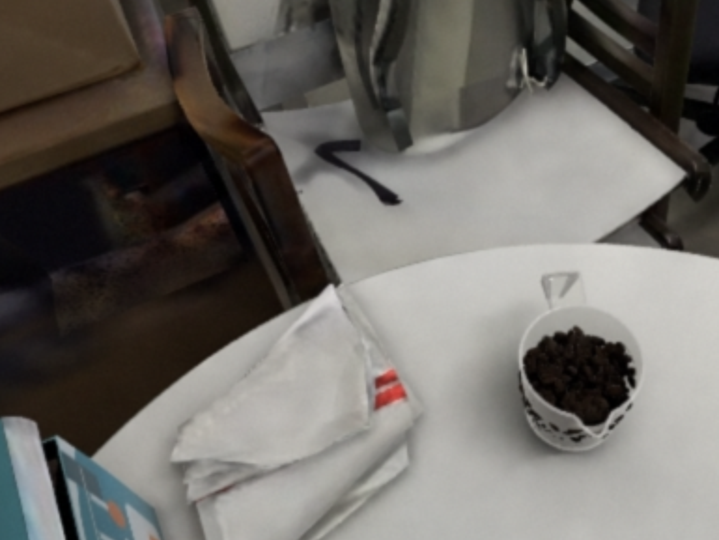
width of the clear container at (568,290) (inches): 3.3
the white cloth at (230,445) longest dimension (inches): 6.2
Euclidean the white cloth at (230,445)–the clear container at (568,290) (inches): 10.2
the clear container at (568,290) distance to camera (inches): 20.5
